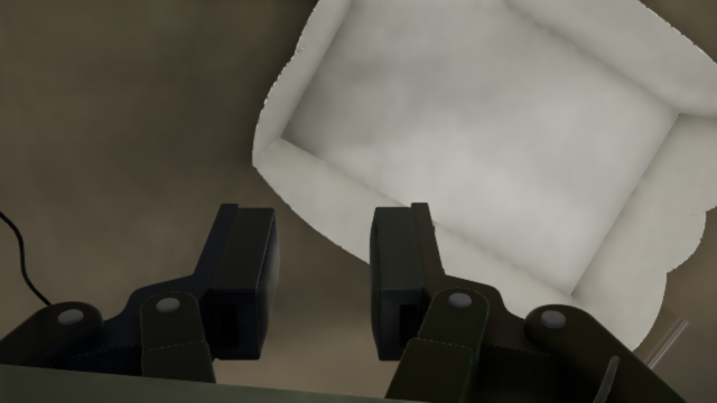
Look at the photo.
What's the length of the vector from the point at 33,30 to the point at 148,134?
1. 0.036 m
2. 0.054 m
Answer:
2
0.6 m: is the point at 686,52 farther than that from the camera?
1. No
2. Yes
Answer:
1
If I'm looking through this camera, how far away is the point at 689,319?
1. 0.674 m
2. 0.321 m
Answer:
2
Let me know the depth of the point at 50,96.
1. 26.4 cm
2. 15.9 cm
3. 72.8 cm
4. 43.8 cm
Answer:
1
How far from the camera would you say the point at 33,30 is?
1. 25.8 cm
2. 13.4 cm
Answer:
1
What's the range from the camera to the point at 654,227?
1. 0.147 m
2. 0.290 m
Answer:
2
